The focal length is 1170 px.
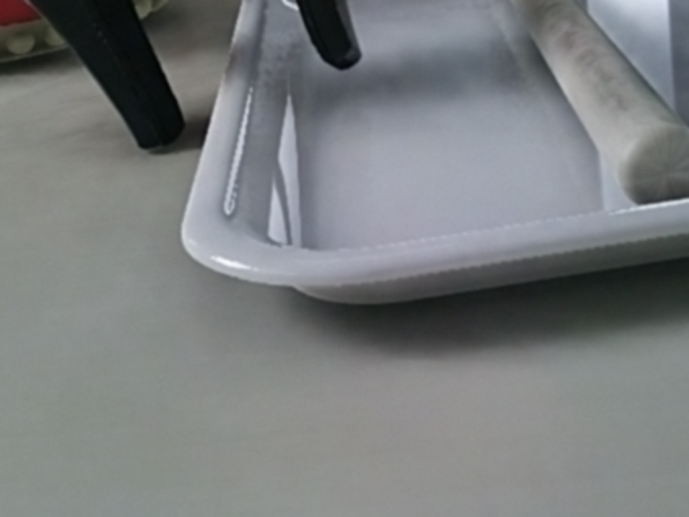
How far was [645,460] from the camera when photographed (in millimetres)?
135

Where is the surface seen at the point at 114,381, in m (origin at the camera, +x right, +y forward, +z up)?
(-0.033, 0.174, -0.017)

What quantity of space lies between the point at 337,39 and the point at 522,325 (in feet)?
0.374

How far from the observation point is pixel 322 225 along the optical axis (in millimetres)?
207

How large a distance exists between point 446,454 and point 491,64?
16.4 centimetres

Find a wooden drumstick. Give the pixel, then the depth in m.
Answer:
[598, 78], 0.209 m

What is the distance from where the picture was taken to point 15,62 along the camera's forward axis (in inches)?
15.23

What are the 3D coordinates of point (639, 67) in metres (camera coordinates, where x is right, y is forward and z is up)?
(0.069, 0.267, 0.045)

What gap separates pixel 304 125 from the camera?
26.2cm

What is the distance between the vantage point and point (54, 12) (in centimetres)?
26.5

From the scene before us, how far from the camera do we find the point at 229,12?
1.363ft

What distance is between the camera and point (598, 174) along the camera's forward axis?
209 mm

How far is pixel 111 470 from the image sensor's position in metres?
0.152
